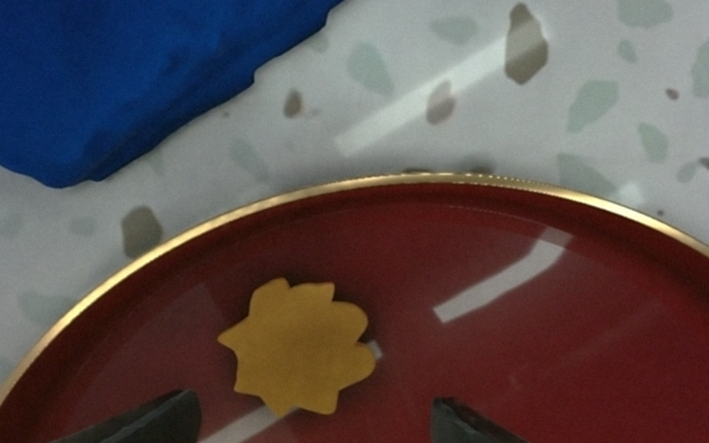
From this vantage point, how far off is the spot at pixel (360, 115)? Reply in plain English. The depth is 14.9 cm.
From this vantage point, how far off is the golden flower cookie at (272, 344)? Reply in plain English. The depth is 13.8 cm.
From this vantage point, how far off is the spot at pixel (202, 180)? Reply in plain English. The depth is 15.1 cm.
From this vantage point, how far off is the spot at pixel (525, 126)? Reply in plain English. The depth is 15.1 cm.
